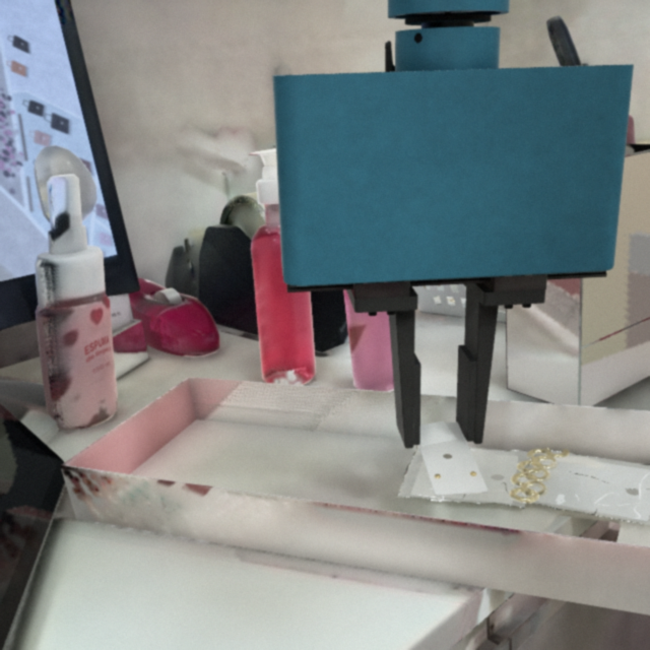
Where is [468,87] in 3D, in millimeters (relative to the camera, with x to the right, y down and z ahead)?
(55, -91, 287)

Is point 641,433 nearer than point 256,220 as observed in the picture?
Yes

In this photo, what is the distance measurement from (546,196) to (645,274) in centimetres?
20.2

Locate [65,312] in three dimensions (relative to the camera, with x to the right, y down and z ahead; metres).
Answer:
(-0.162, -0.008, 0.465)

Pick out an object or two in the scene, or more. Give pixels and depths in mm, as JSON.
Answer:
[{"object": "narrow earring card", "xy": [451, 462], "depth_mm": 337}, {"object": "pink foam pump bottle", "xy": [88, 369], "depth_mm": 482}]

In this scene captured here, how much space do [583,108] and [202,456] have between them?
0.281 meters

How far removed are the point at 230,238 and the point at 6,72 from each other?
0.219 meters

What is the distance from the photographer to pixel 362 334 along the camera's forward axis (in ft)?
1.628

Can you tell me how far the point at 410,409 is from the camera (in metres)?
0.341

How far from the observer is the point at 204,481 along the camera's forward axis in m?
0.412

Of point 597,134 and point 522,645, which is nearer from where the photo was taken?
point 597,134

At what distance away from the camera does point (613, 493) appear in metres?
0.361

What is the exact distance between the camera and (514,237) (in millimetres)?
307

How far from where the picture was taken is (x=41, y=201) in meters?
0.479

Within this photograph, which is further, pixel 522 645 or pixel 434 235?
pixel 522 645

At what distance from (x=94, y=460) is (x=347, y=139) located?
22.6 centimetres

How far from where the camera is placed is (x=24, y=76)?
543 mm

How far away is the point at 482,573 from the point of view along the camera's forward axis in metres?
0.307
